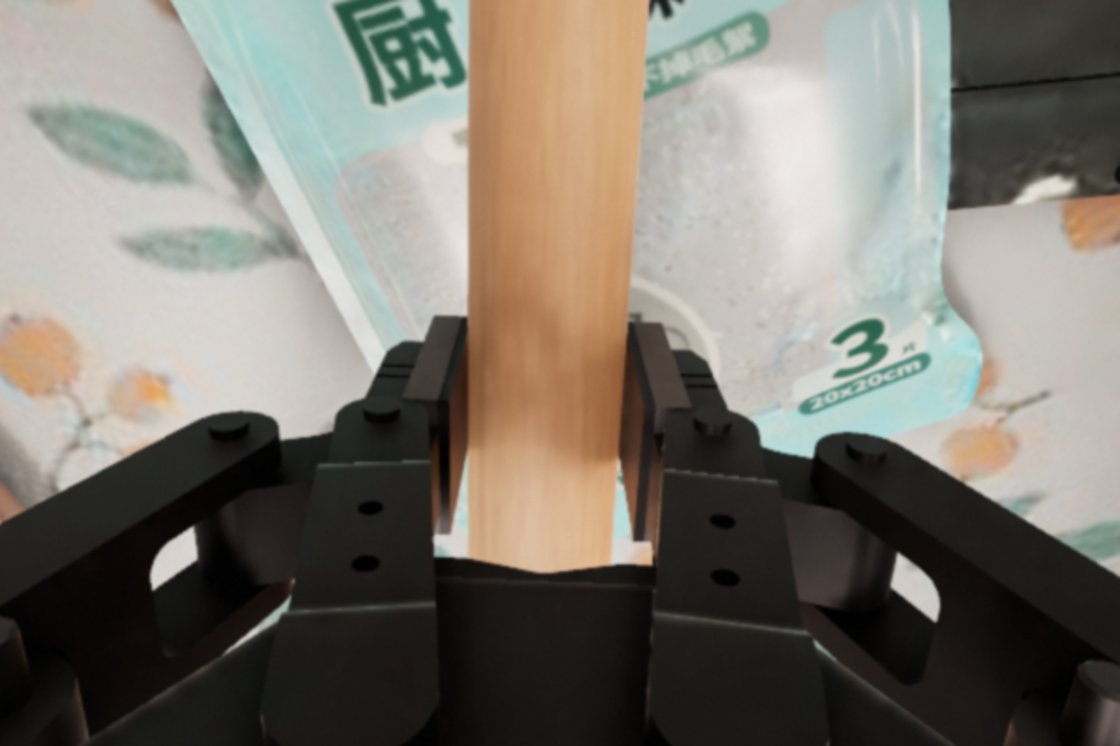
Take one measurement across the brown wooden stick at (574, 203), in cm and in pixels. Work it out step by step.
Actual size ≈ 2.6 cm
Edges: (467, 203), (636, 204)
Size in pixels = √((636 − 467)² + (204 − 203)²) = 169 px
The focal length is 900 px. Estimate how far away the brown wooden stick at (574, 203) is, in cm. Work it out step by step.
Distance from the camera = focal length × actual size / size in pixels = 900 × 2.6 / 169 = 13.8 cm
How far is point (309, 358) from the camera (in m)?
0.266
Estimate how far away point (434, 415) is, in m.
0.125
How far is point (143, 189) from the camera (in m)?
0.243
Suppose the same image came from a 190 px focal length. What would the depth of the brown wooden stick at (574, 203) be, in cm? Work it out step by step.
Distance from the camera = focal length × actual size / size in pixels = 190 × 2.6 / 169 = 2.9 cm
